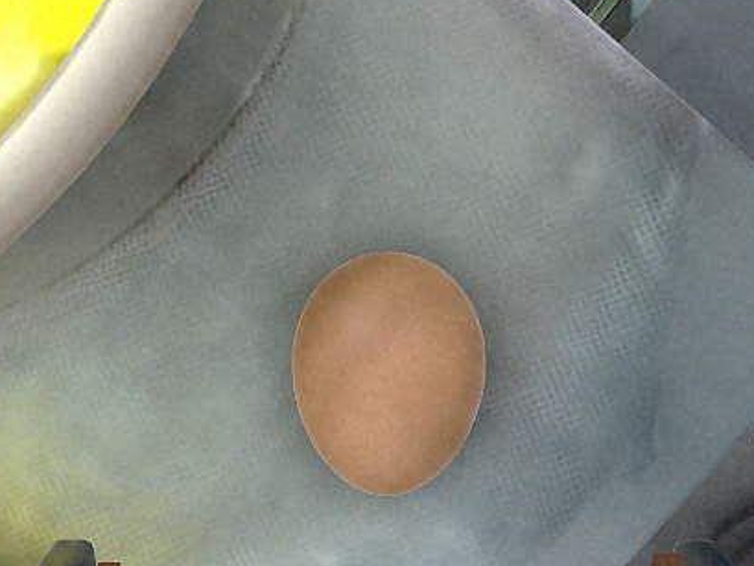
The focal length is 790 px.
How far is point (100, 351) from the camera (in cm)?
19.7
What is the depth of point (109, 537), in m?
0.200
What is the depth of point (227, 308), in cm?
19.4
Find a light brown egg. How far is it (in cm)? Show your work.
Pixel: (395, 330)
Endpoints: (388, 252), (388, 495)
Apparent size = 495 − 252 = 243 px
Real size ≈ 5.0 cm
Depth = focal length × real size / apparent size = 790 × 5.0 / 243 = 16.3 cm
